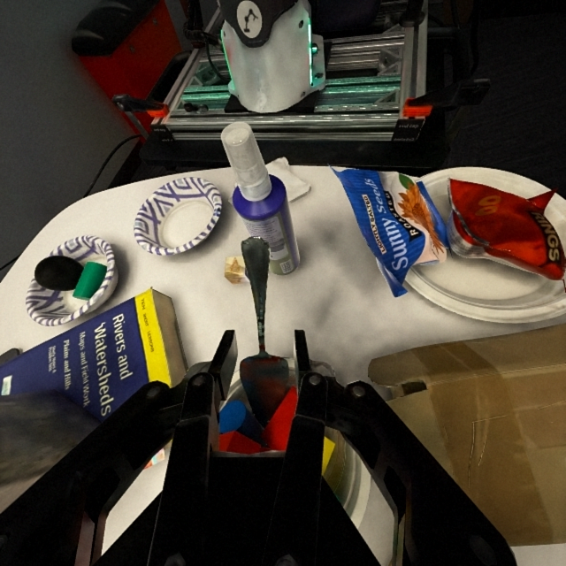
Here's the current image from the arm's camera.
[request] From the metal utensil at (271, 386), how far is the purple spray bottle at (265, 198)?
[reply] 18.1 centimetres
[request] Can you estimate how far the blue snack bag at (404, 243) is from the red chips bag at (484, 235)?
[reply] 10.5 centimetres
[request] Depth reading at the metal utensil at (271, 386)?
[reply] 21.9 centimetres
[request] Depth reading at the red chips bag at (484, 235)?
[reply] 23.7 centimetres
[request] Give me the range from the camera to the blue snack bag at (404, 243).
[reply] 21.3 centimetres
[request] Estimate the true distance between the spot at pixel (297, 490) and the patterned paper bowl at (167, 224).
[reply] 42.1 centimetres
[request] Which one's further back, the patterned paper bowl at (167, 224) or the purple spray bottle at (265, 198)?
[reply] the patterned paper bowl
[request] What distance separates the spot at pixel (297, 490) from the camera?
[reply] 6.0 centimetres
